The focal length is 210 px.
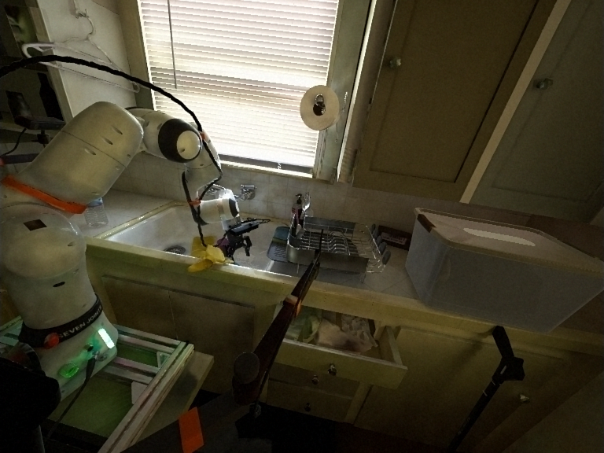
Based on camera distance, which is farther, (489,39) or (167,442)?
(489,39)

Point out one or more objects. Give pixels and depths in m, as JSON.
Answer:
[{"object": "cabinet door", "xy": [410, 116], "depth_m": 0.695}, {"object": "clear plastic bin", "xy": [528, 285], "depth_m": 0.625}, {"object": "black pole", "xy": [506, 370], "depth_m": 0.651}, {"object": "dish rack", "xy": [337, 258], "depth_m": 0.769}]

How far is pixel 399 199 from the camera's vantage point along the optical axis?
1133 millimetres

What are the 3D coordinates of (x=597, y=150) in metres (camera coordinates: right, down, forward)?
(0.950, -0.244, 0.683)

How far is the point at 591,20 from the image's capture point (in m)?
0.570

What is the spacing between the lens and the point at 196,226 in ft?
4.302

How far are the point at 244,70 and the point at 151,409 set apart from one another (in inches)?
49.20

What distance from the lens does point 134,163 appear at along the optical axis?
126.0cm

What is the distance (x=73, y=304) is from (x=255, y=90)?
3.390 ft

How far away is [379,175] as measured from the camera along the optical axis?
774 millimetres

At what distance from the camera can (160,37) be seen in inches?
38.79

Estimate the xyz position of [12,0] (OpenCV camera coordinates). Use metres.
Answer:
(-1.380, -1.080, 1.015)

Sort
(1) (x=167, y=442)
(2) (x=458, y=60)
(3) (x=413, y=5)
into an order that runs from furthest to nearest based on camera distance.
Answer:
(2) (x=458, y=60)
(3) (x=413, y=5)
(1) (x=167, y=442)

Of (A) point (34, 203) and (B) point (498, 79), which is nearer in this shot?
(A) point (34, 203)

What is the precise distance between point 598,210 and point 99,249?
5.972 ft

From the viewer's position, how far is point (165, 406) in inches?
19.53

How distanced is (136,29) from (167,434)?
4.963ft

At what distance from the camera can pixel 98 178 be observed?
1.385 feet
